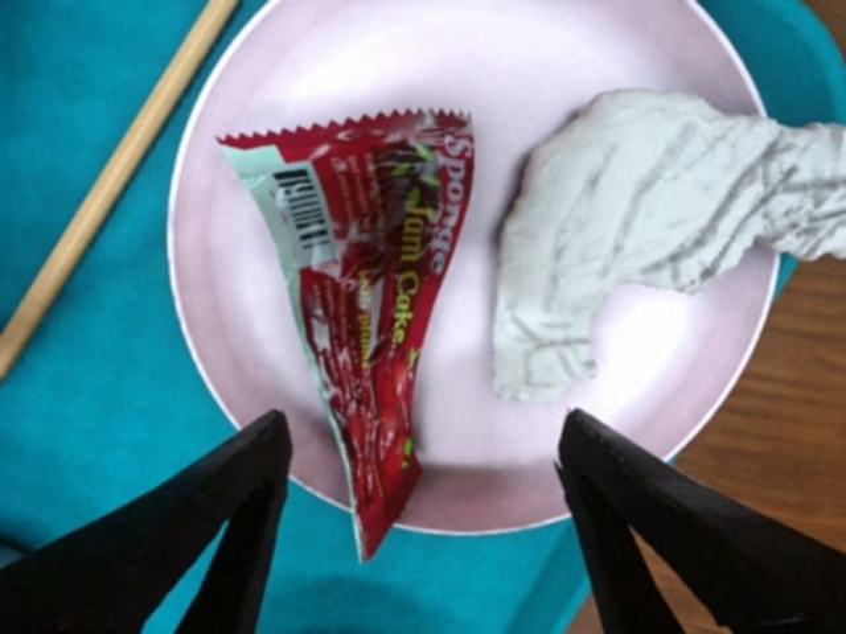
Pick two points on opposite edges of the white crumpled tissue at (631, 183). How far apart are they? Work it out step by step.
Physical span ≈ 6.5 cm
Endpoints: (590, 100), (687, 294)
Span in pixels = √((687 - 590)² + (294 - 100)²) = 217 px
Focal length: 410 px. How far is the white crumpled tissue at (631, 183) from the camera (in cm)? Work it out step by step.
Distance = focal length · physical span / span in pixels = 410 · 6.5 / 217 = 12.3 cm
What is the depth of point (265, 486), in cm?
8.7
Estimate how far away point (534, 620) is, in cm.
18.1
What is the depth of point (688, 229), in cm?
11.7
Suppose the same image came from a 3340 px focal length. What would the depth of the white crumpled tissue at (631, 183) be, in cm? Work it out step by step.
Distance = focal length · physical span / span in pixels = 3340 · 6.5 / 217 = 100.0 cm
